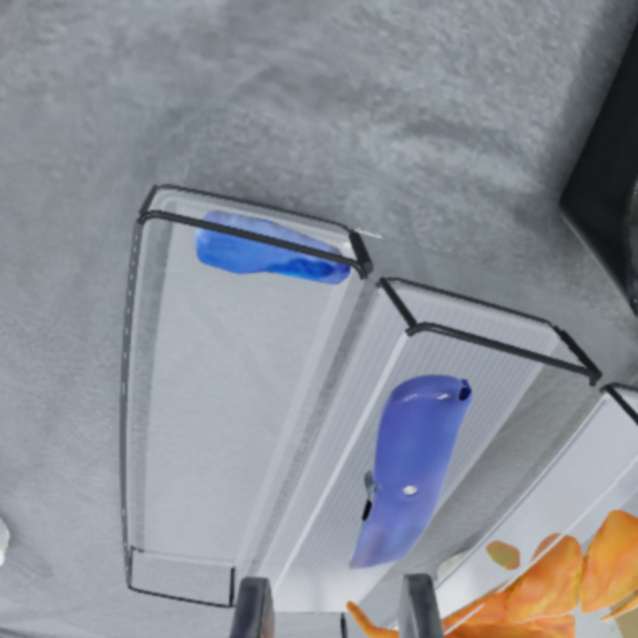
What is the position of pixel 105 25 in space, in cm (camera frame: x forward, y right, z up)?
(12.3, -7.1, 9.9)

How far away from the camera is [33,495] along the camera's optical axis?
0.790 feet

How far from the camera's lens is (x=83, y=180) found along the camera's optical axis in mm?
151

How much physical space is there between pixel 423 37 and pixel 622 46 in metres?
0.087

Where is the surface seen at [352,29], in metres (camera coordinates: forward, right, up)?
(0.133, 0.010, 0.095)

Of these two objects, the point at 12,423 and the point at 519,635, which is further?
the point at 12,423

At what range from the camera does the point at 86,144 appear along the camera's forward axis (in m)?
0.145

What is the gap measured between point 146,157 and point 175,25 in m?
0.047

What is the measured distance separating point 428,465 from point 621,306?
0.141 metres

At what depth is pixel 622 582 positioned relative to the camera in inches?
5.66

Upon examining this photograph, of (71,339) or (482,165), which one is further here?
(71,339)

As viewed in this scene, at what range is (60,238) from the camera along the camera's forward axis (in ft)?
0.529

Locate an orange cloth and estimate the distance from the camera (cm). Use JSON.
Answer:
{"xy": [512, 627], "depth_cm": 17.7}

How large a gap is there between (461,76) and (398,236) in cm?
6.7

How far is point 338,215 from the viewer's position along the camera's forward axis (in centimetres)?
17.2

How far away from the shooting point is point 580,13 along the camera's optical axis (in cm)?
13.2

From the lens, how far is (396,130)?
0.504ft

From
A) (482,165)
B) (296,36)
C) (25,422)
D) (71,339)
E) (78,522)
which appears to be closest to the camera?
(296,36)
